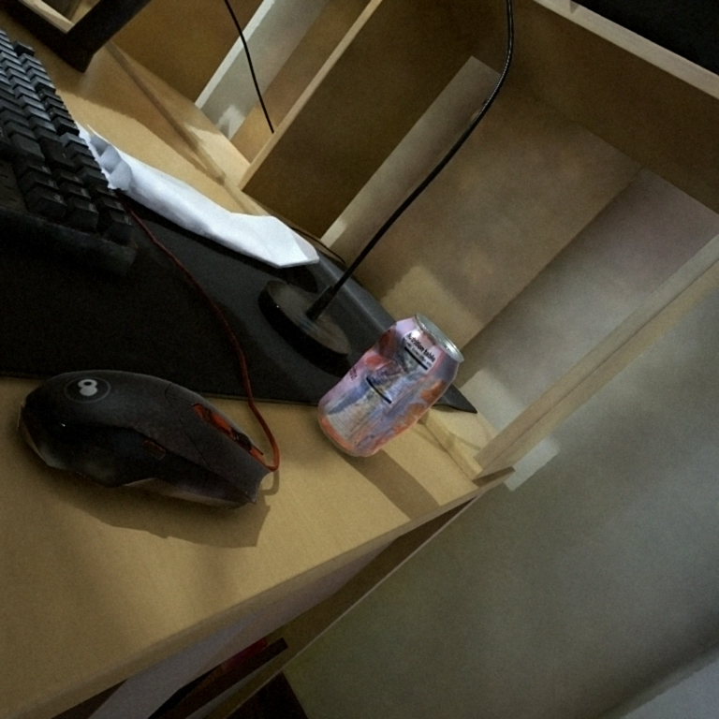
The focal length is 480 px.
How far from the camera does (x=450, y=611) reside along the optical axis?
84.7 cm

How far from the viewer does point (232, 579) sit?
0.734 ft

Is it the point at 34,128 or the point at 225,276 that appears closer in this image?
the point at 34,128

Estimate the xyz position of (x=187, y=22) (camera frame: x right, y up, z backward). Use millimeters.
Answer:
(-403, 792, -1138)

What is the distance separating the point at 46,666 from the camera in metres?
0.150

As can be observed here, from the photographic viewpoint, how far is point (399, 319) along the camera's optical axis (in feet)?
3.017

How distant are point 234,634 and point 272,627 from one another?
0.358 m

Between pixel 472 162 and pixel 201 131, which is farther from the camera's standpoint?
pixel 201 131

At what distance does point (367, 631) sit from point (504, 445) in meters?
0.564

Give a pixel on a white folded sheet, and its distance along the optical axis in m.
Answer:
[271, 232], 0.677 m

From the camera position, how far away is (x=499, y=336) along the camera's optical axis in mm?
865

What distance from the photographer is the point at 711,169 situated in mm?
617

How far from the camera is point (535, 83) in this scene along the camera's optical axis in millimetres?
802

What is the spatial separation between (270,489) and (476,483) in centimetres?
35.5

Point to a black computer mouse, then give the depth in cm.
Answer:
[117,451], 19.9 cm

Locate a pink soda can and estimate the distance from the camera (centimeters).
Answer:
(395, 393), 37.5 centimeters

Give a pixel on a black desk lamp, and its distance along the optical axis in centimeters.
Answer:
(284, 301), 50.7 centimeters

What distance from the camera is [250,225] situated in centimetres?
67.6

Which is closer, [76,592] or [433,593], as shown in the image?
[76,592]

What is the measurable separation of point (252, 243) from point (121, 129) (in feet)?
0.853

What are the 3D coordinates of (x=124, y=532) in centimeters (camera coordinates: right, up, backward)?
(-9.9, -7.2, -20.3)

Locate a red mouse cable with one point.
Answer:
[242, 361]
